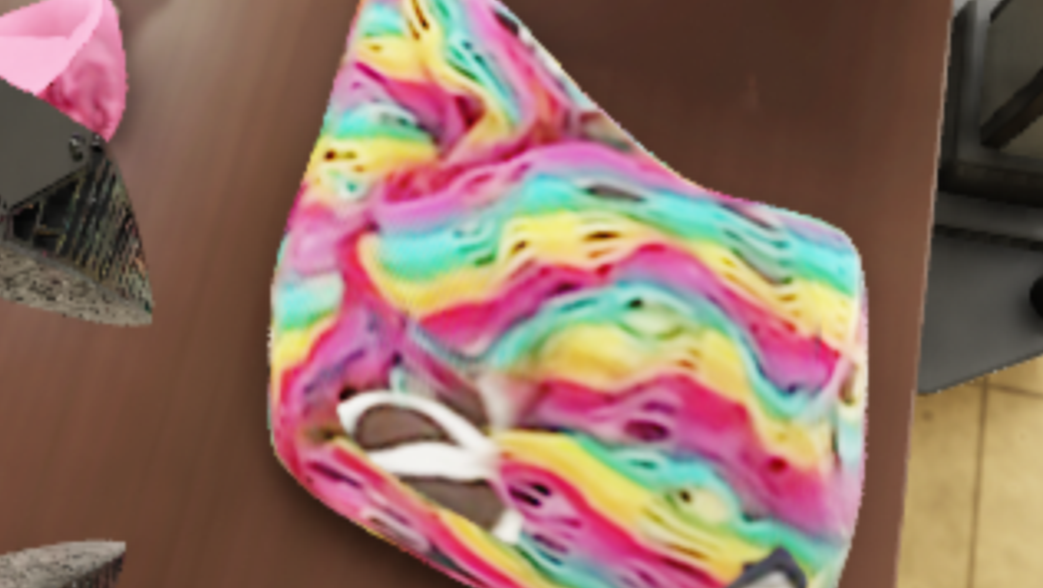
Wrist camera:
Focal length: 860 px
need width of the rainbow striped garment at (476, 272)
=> The rainbow striped garment at (476, 272) is roughly 159 millimetres across.
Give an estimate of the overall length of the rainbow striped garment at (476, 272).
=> The maximum extent of the rainbow striped garment at (476, 272) is roughly 226 millimetres.
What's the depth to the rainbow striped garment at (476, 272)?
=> Relative to the camera, the rainbow striped garment at (476, 272) sits at a depth of 297 millimetres.
